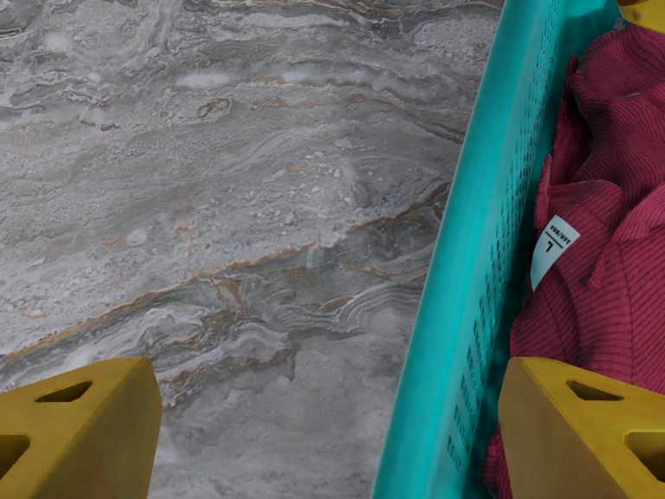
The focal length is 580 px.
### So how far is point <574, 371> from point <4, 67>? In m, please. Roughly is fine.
about 0.41 m

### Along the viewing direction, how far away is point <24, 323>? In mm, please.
about 290 mm

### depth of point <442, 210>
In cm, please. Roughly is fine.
about 31 cm

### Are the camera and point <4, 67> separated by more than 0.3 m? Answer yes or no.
yes

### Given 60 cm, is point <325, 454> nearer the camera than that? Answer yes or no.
yes

